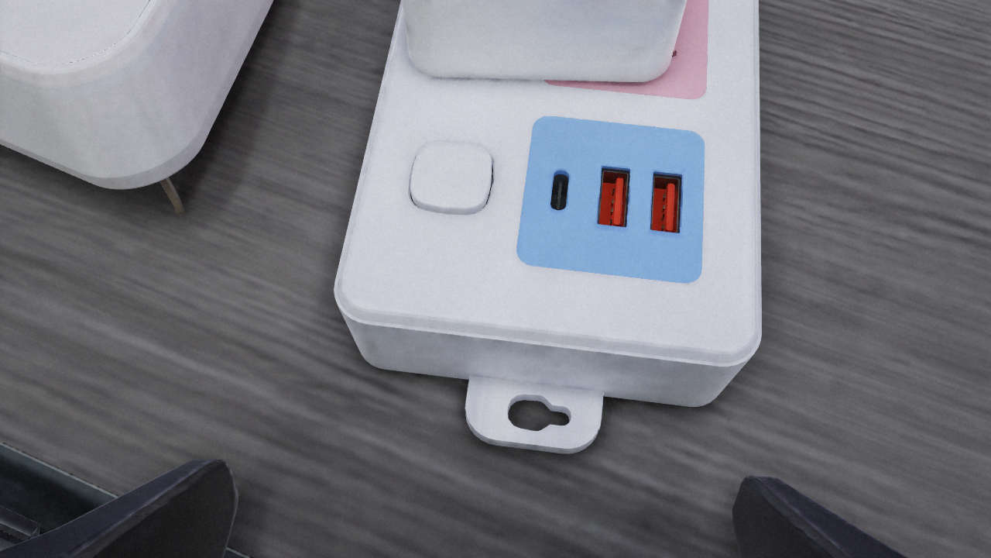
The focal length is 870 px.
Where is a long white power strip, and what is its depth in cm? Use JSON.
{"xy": [640, 266], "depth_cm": 15.9}
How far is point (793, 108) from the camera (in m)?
0.214
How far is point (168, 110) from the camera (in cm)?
16.7
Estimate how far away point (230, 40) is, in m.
0.187
